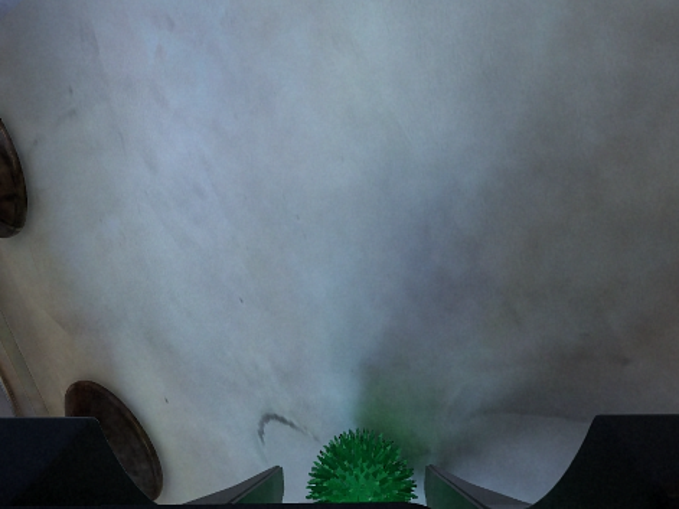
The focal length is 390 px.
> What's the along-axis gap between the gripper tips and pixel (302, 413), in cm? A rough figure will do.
3 centimetres
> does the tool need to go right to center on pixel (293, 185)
no
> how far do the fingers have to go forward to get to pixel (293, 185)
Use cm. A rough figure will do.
3 centimetres
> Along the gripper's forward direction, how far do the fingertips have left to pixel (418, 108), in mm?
10 millimetres
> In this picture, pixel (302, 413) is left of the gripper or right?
left
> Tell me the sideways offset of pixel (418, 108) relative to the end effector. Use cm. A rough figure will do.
right by 2 centimetres
